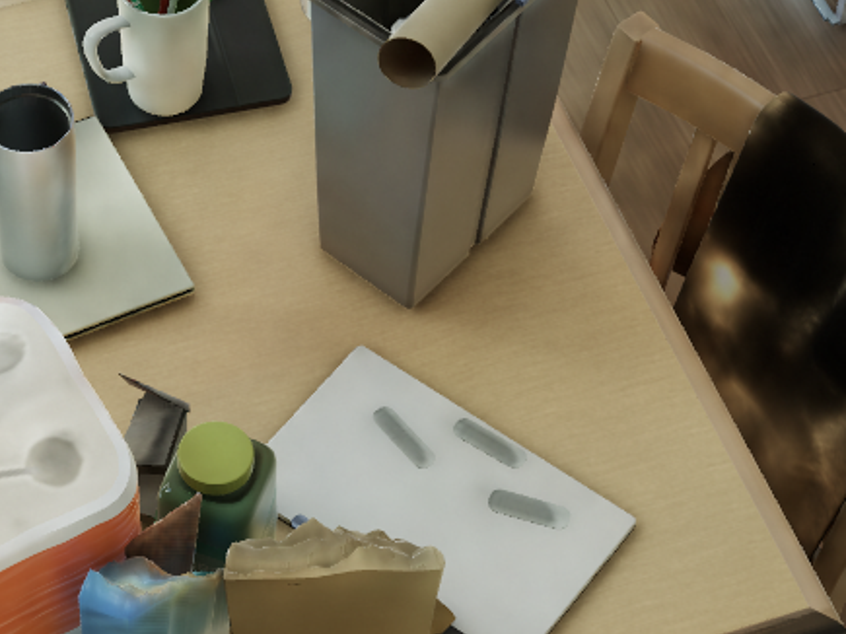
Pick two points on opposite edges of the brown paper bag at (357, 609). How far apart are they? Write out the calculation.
Real size: about 16.5 cm
Opposite edges: (229, 623), (441, 601)
Size in the image = sqrt((441 - 229)^2 + (623 - 601)^2) = 213 px
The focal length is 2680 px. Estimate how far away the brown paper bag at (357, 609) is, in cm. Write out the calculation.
Depth = focal length * real size / size in the image = 2680 * 16.5 / 213 = 207.6 cm
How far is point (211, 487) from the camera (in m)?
2.11
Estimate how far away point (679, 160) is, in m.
3.55
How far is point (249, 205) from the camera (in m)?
2.52
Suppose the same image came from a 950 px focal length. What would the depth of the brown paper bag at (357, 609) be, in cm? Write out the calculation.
Depth = focal length * real size / size in the image = 950 * 16.5 / 213 = 73.6 cm
